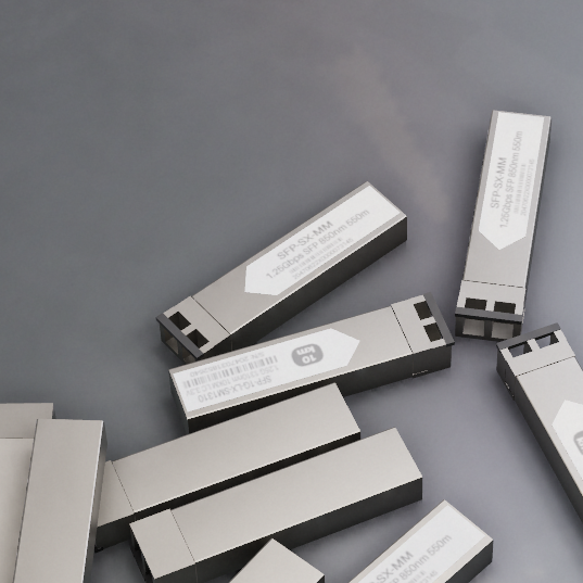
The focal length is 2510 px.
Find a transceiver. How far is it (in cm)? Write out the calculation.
Position in the image: (499, 190)
Edges: (472, 221), (536, 231)
Size in pixels = √((536 − 472)² + (231 − 221)²) = 65 px
True size ≈ 1.4 cm
Distance = focal length × true size / size in pixels = 2510 × 1.4 / 65 = 54.1 cm
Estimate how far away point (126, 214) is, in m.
0.549
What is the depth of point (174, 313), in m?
0.520
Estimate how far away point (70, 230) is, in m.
0.546
